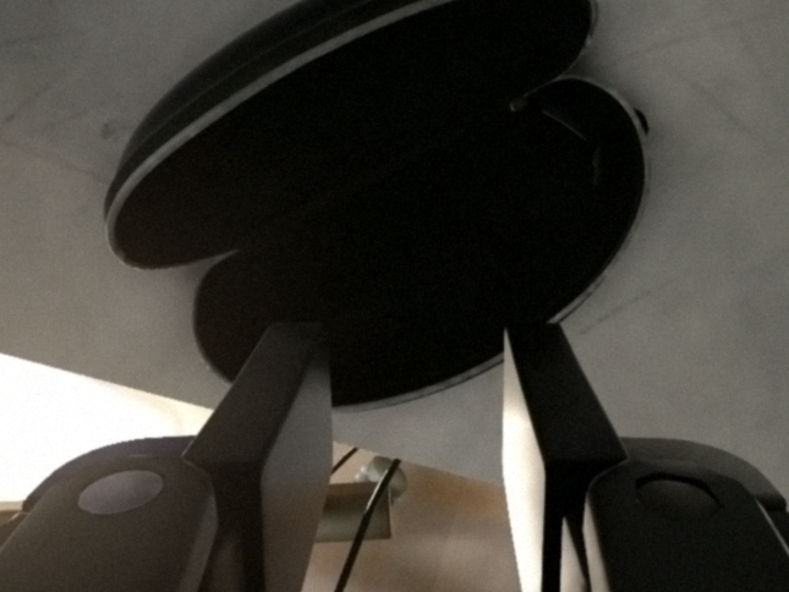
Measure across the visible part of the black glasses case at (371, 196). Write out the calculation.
True size ≈ 15.3 cm
Endpoints: (195, 284), (601, 82)
Size in the image = sqrt((601 - 195)^2 + (284 - 82)^2) = 453 px
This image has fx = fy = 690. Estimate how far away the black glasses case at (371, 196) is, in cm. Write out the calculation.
Distance from the camera = focal length * true size / size in the image = 690 * 15.3 / 453 = 23.3 cm
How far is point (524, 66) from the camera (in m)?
0.228
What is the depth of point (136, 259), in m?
0.217
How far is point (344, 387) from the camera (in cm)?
23.5
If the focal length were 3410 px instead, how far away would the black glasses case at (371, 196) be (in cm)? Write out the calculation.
Distance from the camera = focal length * true size / size in the image = 3410 * 15.3 / 453 = 115.2 cm
